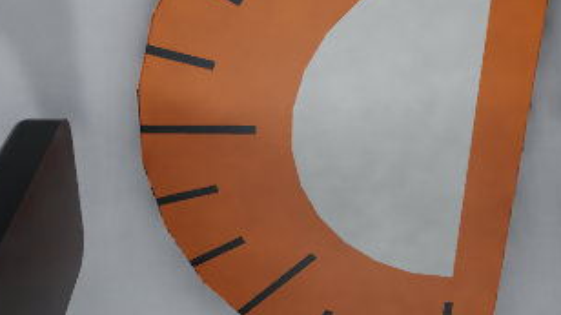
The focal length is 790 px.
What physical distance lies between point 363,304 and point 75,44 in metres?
0.061

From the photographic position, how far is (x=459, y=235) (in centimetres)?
12.3

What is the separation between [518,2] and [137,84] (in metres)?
0.054

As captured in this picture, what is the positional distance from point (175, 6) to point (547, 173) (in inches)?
2.46

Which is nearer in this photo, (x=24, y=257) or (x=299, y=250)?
(x=24, y=257)

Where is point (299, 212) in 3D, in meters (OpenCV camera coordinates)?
(0.003, 0.008, 0.120)

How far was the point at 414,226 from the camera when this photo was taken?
0.400ft

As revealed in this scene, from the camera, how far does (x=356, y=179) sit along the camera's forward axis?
0.118m

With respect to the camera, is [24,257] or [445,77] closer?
[24,257]

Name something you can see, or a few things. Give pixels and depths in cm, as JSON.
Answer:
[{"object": "protractor", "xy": [297, 210], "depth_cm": 12.0}]

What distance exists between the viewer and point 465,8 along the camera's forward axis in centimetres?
10.5

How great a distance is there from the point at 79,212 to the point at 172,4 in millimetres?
30

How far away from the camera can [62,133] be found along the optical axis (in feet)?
0.313

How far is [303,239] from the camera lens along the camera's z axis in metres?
0.123

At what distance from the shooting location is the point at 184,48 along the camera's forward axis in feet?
0.351

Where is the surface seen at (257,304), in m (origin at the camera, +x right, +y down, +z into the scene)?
(-0.004, 0.024, 0.129)

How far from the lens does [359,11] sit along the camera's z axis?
4.13 inches
